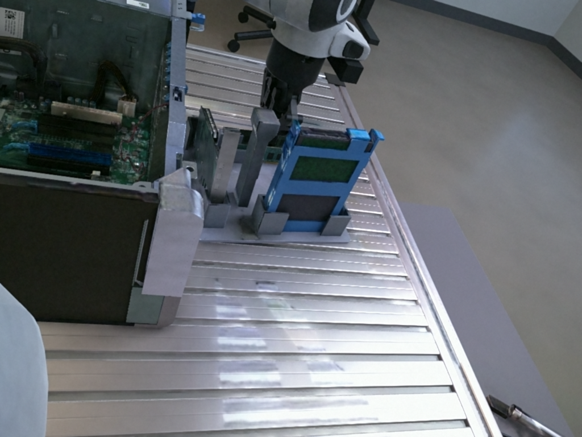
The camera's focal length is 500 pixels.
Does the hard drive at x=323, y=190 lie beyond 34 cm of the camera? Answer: Yes
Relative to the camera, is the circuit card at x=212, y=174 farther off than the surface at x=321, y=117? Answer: No
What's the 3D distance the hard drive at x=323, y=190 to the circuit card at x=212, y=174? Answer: 13.8 cm
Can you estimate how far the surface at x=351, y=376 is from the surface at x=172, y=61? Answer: Roughly 39.8 cm.
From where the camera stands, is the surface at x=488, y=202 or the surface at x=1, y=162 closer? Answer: The surface at x=1, y=162 is nearer.
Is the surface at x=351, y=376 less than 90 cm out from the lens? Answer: Yes
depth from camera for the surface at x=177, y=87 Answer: 51.0 cm from the camera.
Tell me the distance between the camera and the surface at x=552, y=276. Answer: Close to 196.1 cm.
